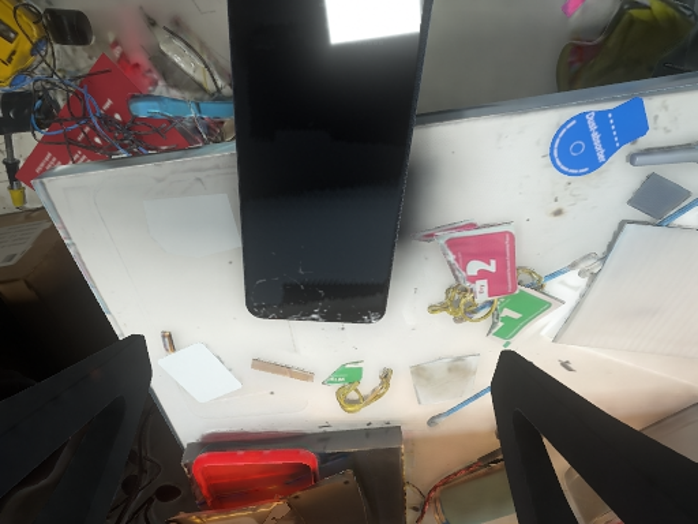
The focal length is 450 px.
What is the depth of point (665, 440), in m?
0.299
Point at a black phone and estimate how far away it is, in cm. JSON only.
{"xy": [299, 64], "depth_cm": 17.5}
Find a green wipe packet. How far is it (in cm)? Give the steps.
Position in the image: (535, 304)
Endpoints: (486, 334), (542, 292)
Span in the image = √((542 − 486)² + (334 − 292)²) = 70 px
Real span ≈ 4.0 cm
Distance from the camera = focal length × real span ÷ span in the image = 450 × 4.0 ÷ 70 = 25.7 cm
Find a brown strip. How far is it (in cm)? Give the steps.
Position in the image: (306, 374)
Endpoints: (250, 363), (313, 378)
Span in the image = √((313 − 250)² + (378 − 363)²) = 65 px
Real span ≈ 4.0 cm
Distance from the camera = focal length × real span ÷ span in the image = 450 × 4.0 ÷ 65 = 27.7 cm
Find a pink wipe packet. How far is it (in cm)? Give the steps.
Position in the image: (486, 269)
Endpoints: (460, 221), (478, 302)
Span in the image = √((478 − 460)² + (302 − 221)²) = 83 px
Real span ≈ 4.5 cm
Distance from the camera = focal length × real span ÷ span in the image = 450 × 4.5 ÷ 83 = 24.4 cm
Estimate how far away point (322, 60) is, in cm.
17.4
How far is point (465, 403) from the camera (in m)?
0.292
